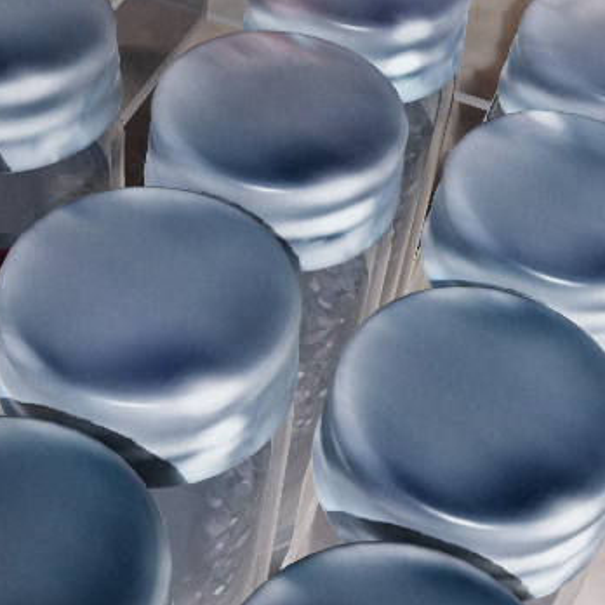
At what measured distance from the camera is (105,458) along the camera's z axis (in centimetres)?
14.9

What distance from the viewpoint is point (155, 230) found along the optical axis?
17.5 cm

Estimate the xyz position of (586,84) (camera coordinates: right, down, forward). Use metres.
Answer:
(0.049, -0.038, 0.209)

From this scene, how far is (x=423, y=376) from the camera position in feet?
0.533

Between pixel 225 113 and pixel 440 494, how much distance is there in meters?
0.074

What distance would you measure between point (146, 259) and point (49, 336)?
0.060ft

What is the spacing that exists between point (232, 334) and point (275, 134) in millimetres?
41

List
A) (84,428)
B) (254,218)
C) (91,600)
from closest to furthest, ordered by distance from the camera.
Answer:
(91,600), (84,428), (254,218)

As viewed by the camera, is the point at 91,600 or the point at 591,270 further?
the point at 591,270

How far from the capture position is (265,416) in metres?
0.169

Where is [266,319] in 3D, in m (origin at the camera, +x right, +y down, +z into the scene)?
(-0.005, 0.002, 0.166)

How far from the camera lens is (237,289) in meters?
0.169

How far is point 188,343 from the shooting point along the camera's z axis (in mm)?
162

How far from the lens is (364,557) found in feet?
0.472

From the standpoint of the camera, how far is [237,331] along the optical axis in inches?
6.48

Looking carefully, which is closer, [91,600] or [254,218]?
[91,600]

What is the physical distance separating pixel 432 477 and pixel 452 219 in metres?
0.049

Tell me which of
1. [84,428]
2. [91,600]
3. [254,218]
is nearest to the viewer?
[91,600]

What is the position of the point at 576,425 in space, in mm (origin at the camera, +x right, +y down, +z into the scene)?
(36, 16, 160)

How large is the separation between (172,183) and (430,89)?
60mm

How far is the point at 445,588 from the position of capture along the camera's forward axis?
0.142m

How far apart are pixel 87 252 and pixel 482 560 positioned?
6.7cm

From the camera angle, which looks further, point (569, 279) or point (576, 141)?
point (576, 141)
